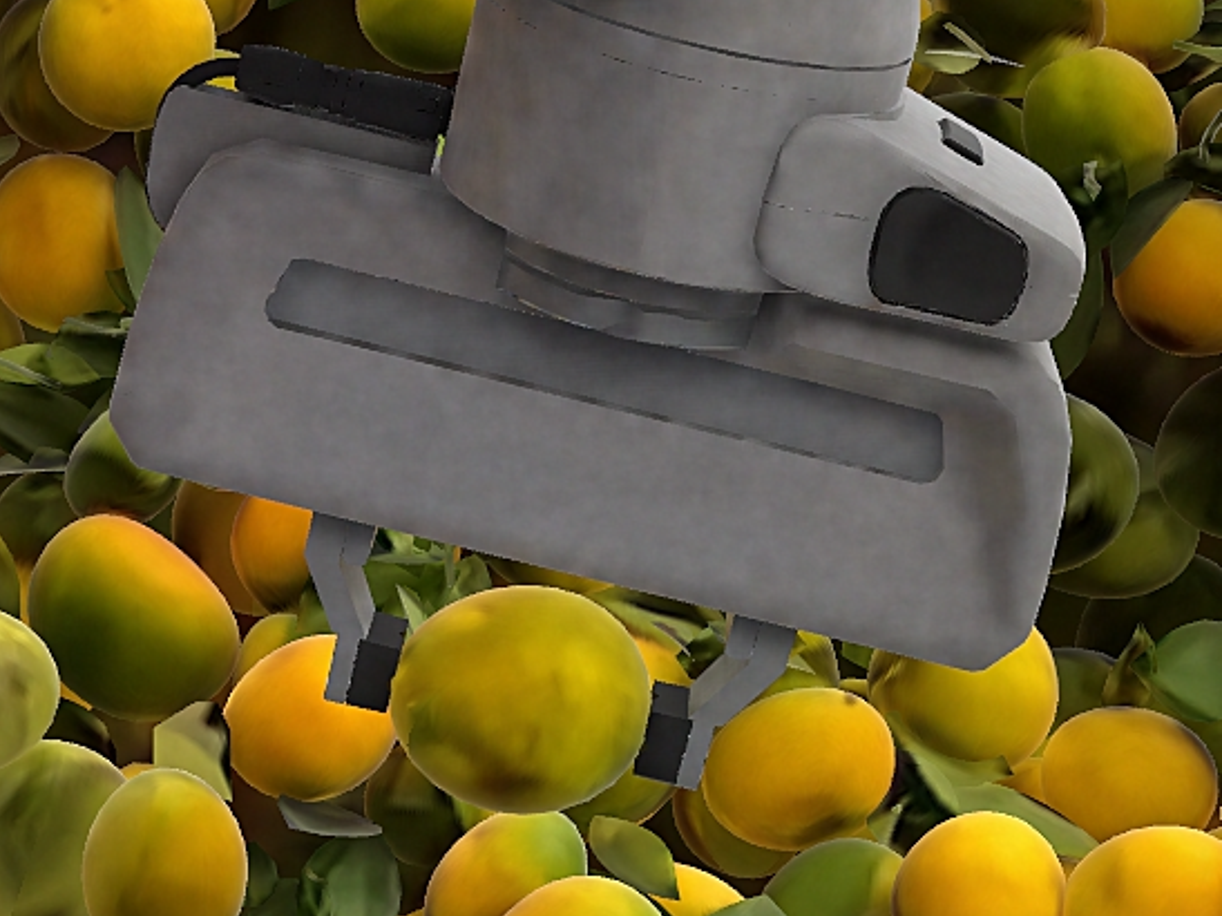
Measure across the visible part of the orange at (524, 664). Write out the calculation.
Real span ~ 5.1 cm
Opposite edges: (508, 812), (533, 585)
Apparent span = sqrt((533 - 508)**2 + (812 - 585)**2) = 228 px
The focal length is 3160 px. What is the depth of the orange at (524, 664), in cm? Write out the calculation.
Distance from the camera = focal length * real span / apparent span = 3160 * 5.1 / 228 = 70.7 cm
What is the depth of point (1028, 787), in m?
1.00
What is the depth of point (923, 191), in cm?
61.2
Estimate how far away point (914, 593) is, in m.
0.66
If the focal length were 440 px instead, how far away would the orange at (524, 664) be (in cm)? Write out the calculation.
Distance from the camera = focal length * real span / apparent span = 440 * 5.1 / 228 = 9.8 cm
